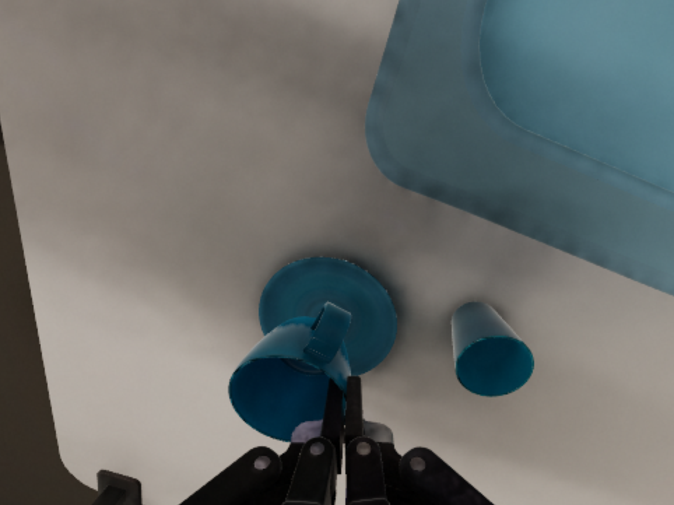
Judging by the image, how wide do you think the blue cup at pixel (501, 367) is? Measure in meters.
0.040 m

Work out how long the blue cup at pixel (501, 367) is. Measure in meters.
0.058 m

What is the distance between the blue mug at pixel (274, 386) and the blue cup at pixel (501, 367), measured point to point? Measure in meters.
0.136 m

If I'm looking through this camera, how far away is the blue cup at pixel (501, 367)? Measure in meters.
0.198 m

